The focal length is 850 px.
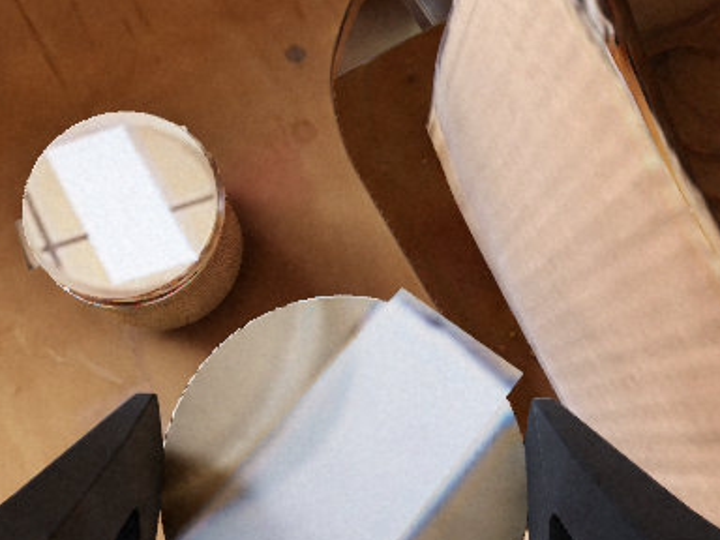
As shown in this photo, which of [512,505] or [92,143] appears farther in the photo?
[92,143]

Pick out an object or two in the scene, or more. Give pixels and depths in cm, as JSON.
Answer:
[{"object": "tan disc", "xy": [285, 477], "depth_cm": 11.6}]

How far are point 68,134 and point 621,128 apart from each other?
14.4 cm

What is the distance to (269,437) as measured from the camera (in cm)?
11.8

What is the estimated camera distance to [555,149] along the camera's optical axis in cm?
17.1

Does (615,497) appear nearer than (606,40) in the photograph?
Yes

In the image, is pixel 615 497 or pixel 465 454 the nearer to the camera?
pixel 615 497

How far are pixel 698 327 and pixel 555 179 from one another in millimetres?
45

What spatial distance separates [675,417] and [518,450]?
7.5 cm

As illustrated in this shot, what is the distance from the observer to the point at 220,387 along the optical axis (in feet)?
0.39

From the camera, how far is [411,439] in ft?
0.39

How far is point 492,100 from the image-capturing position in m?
0.20

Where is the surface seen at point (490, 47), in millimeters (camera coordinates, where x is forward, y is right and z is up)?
(190, 29, 50)

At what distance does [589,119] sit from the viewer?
0.15 metres

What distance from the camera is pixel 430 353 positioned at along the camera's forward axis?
0.394ft

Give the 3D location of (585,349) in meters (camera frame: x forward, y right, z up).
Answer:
(0.209, 0.054, -0.019)

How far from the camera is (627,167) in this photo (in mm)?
143
